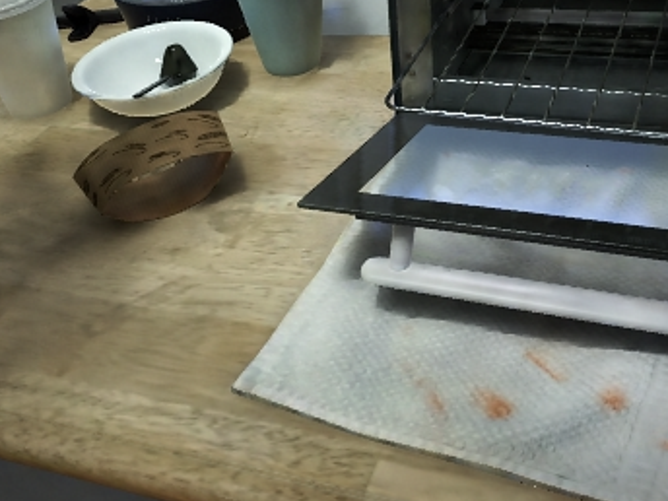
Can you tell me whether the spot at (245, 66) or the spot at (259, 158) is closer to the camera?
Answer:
The spot at (259, 158) is closest.
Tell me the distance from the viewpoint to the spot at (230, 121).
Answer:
The camera is 27.2 in from the spot at (230, 121).
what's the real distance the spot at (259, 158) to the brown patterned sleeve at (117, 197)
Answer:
Best guess: 4.3 in.
